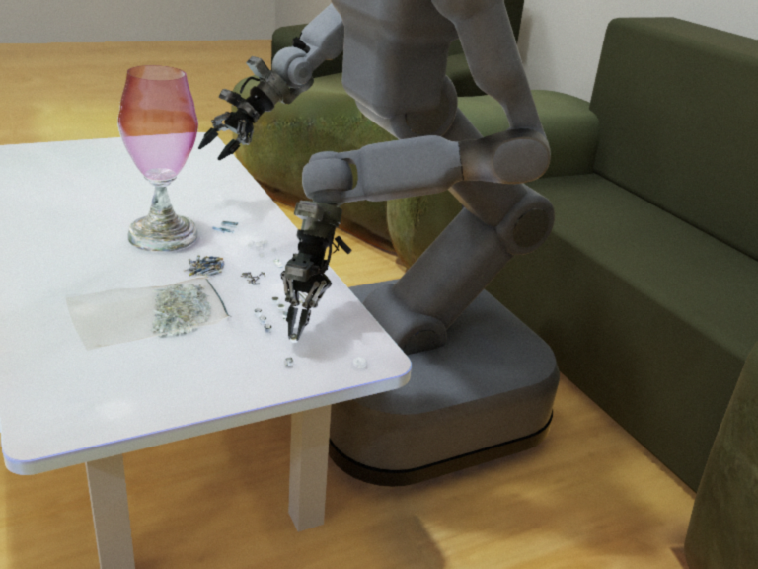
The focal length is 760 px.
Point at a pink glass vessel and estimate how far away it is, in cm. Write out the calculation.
Position in the image: (160, 95)
Endpoints: (157, 65), (157, 251)
Size in pixels = 251 - 65 = 186 px
True size: about 40.7 cm
Depth = focal length * true size / size in pixels = 760 * 40.7 / 186 = 166.3 cm
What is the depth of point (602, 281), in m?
1.97
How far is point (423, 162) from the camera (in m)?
1.35
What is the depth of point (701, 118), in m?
2.10
